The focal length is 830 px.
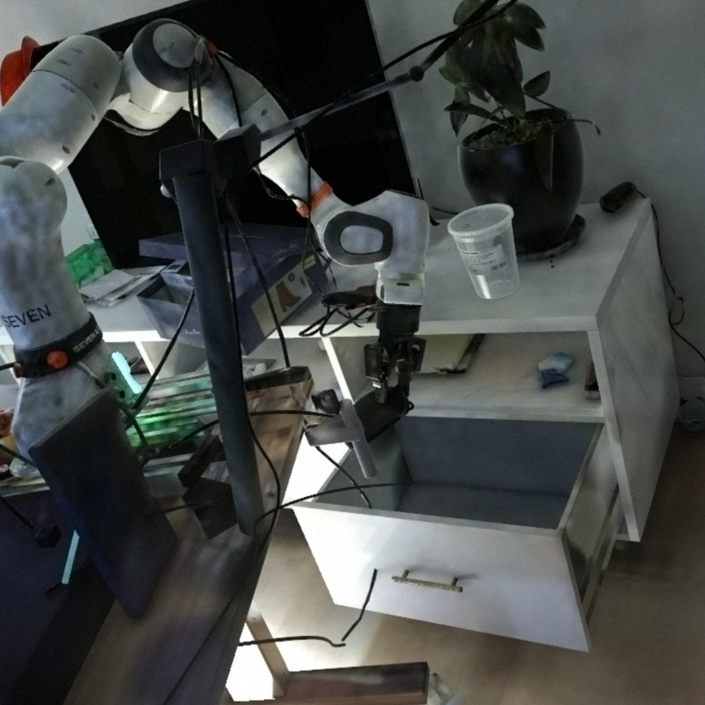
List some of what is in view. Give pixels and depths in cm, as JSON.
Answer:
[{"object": "dark rectangular panel", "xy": [79, 469], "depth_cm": 84.5}, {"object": "clear plastic tub", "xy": [483, 251], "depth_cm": 146.2}, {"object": "potted plant", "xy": [511, 167], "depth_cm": 148.1}]

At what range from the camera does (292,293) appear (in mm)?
1711

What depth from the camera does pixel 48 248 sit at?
3.527ft

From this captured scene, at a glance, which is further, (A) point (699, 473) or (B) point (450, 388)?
(A) point (699, 473)

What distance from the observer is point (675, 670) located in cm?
145.7

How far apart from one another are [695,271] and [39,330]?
4.443 feet

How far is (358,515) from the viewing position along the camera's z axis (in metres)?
1.477

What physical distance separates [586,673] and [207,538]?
865 millimetres

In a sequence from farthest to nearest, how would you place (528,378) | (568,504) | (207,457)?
(528,378) → (568,504) → (207,457)

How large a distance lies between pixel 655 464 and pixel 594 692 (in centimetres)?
47.8

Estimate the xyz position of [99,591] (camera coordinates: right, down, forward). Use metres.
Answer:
(-0.279, 0.264, 0.918)

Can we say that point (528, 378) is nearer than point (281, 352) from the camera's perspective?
Yes

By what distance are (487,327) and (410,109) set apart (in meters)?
0.648

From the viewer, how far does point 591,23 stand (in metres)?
1.610

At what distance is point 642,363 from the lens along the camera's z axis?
162.7cm

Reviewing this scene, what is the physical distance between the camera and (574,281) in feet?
4.870

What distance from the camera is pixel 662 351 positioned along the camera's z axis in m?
1.772

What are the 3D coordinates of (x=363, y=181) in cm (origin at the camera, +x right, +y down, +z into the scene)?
(2.3, -35.9, 174.7)
